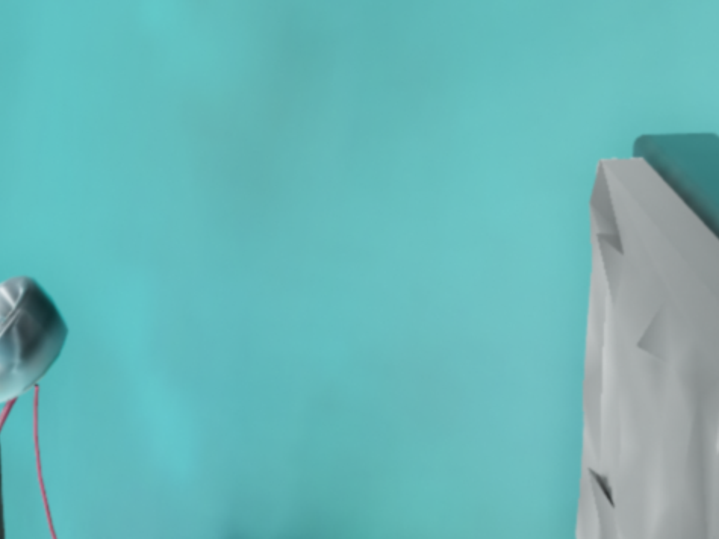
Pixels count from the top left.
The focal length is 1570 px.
Operator: Point [138, 364] is less than 7 centimeters from camera, true? Reply YES or NO.
Robot: NO
Operator: I want to know how far point [698, 143] is from the camera.
Robot: 7.3 centimeters
Operator: Estimate depth: point [689, 149].
Robot: 7.2 centimeters
Operator: Point [522, 191] from point [138, 364], distance?
Robot: 3.6 centimeters
Operator: camera to point [507, 339] distance pls
Robot: 11.9 centimeters
Operator: Could you estimate how far point [522, 191] is from the camera?
Robot: 11.8 centimeters
